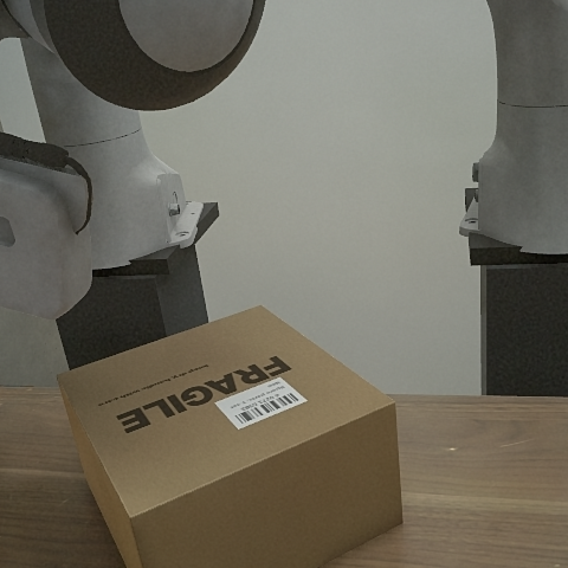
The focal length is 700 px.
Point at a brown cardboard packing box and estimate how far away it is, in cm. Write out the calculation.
Position in the image: (214, 445)
Opposite edges: (97, 501), (393, 400)
Span in the image = √((393 - 97)² + (501 - 400)²) = 313 px
Actual span ≈ 17.1 cm
Distance = focal length × actual span / span in the image = 700 × 17.1 / 313 = 38.2 cm
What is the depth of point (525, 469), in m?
0.430
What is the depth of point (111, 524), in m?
0.402
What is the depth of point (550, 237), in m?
0.683
